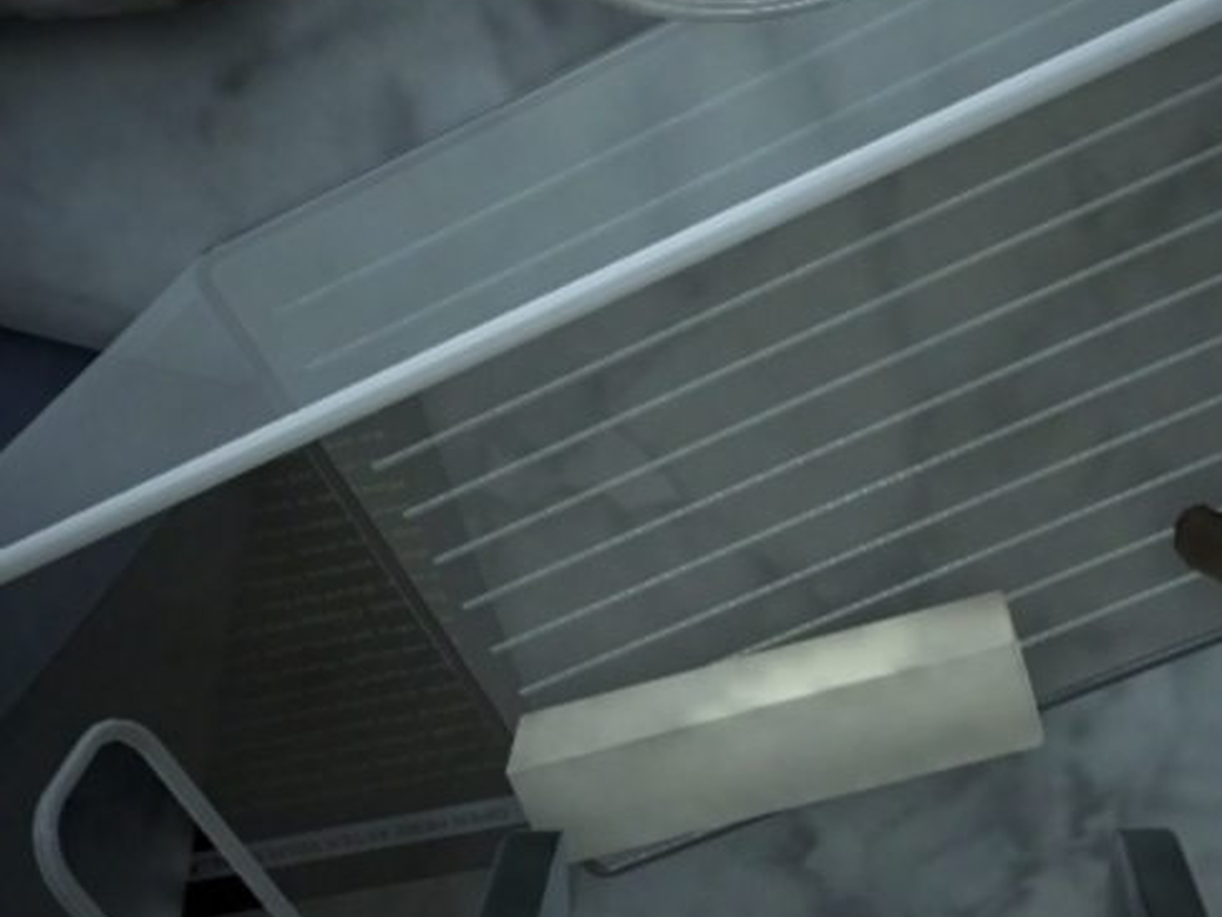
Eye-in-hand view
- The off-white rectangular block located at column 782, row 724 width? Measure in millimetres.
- It measures about 29 millimetres.
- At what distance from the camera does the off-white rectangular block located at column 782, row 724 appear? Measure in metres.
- Its depth is about 0.277 metres.
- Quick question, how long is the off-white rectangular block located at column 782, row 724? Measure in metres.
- It measures roughly 0.094 metres.
